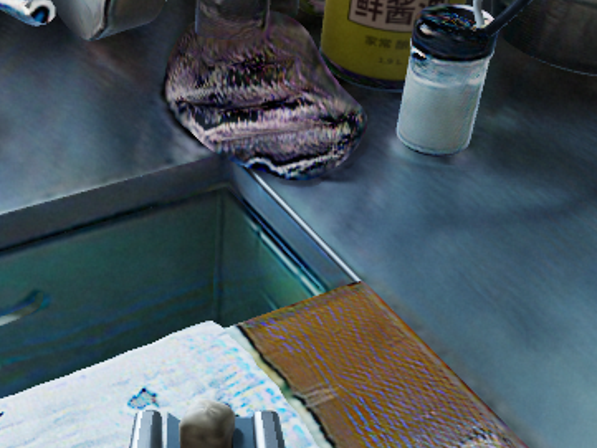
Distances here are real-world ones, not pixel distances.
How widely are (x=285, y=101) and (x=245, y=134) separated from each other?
0.056m

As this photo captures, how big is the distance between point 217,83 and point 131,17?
9.7 cm

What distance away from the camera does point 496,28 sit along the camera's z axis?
726 mm

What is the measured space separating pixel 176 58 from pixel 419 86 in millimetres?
243

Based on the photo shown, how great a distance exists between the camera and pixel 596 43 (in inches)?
34.95

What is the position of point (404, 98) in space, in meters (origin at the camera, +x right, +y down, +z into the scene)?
(0.084, -0.101, 0.782)

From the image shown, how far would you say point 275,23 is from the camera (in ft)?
3.004

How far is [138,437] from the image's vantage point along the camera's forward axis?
0.424ft

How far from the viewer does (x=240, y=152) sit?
752 millimetres

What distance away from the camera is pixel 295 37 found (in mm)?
902

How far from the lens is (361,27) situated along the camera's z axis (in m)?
0.834

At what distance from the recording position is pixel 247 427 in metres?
0.134

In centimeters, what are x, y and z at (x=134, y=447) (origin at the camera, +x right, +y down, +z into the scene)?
(-2.3, 3.1, 12.8)

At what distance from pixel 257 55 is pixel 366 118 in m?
0.118
